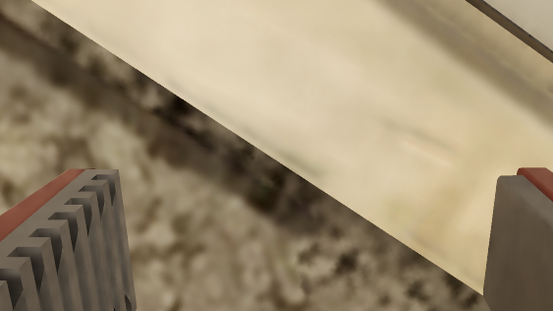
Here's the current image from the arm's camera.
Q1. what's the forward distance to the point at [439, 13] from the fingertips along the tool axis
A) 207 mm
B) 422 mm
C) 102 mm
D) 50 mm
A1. D

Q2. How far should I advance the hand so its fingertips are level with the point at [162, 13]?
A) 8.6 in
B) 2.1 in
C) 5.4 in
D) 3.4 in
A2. B

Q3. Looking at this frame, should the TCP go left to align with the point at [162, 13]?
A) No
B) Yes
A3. B

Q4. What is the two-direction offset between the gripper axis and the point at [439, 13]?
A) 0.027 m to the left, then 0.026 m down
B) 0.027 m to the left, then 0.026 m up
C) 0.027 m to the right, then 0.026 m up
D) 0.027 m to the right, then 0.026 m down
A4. C

